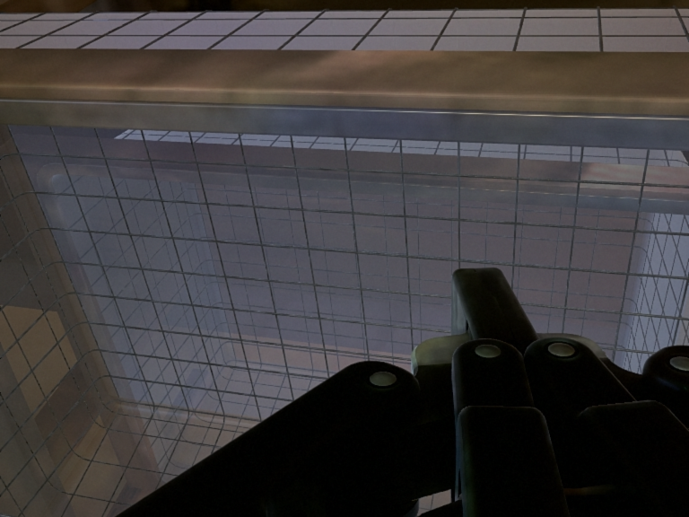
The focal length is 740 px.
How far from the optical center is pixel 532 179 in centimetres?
43.5

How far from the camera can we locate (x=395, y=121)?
231 mm

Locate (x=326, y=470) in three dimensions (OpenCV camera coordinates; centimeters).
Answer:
(-0.3, 3.0, 10.7)

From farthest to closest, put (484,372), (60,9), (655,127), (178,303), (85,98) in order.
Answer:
(60,9) > (178,303) > (85,98) > (655,127) > (484,372)

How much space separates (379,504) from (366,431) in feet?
0.063

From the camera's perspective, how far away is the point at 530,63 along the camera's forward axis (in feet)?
0.770

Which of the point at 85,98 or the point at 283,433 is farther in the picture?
the point at 85,98

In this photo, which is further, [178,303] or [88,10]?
[88,10]

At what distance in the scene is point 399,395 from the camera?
0.116 metres

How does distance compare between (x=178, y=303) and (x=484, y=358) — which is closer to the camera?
(x=484, y=358)

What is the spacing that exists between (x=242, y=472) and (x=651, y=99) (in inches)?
6.50

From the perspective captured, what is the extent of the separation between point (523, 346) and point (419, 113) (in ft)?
0.365

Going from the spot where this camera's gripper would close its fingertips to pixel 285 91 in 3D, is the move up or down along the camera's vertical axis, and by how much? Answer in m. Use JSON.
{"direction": "up", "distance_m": 0.065}

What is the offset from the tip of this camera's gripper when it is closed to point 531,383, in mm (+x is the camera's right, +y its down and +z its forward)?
(1, 9, -48)

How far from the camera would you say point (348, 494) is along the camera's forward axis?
0.129 metres

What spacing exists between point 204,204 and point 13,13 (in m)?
0.163

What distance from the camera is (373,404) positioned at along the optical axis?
0.373 ft

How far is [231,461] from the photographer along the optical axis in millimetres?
101

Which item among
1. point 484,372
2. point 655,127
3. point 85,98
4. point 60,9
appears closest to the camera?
point 484,372

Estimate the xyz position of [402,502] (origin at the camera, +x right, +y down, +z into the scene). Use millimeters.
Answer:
(10, 40, 123)

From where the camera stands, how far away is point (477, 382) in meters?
0.116

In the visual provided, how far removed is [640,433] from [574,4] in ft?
2.781

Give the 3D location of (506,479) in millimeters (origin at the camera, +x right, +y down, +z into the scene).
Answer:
(19, 26, 89)

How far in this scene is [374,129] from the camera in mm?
234

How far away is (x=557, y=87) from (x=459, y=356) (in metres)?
0.124

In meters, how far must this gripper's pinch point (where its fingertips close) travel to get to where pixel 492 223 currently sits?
0.297

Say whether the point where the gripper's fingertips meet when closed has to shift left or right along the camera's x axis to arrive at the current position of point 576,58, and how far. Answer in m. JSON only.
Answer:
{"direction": "right", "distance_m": 0.043}
